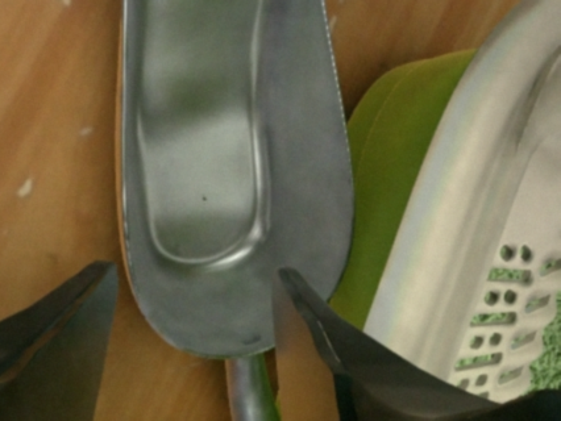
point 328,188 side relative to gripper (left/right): right
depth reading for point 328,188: 0.196 m
